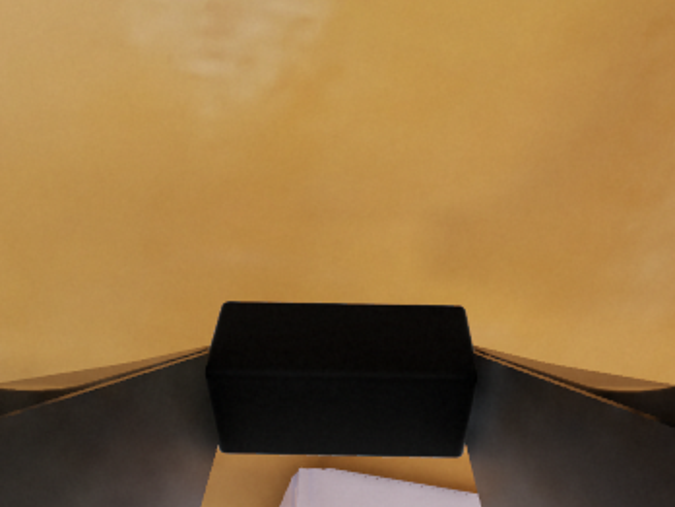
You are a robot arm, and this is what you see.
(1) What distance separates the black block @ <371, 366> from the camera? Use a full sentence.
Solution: In camera coordinates, the black block @ <371, 366> has a depth of 10.7 cm.
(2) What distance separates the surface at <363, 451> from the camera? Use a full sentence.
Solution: In camera coordinates, the surface at <363, 451> has a depth of 12.0 cm.
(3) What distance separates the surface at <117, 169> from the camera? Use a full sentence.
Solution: In camera coordinates, the surface at <117, 169> has a depth of 17.1 cm.
